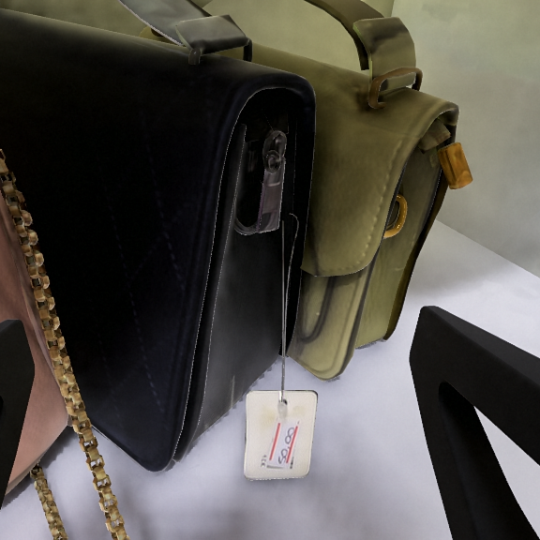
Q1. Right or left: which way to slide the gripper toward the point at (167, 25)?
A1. left

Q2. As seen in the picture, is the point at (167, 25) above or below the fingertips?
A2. above

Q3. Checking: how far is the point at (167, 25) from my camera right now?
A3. 174 mm

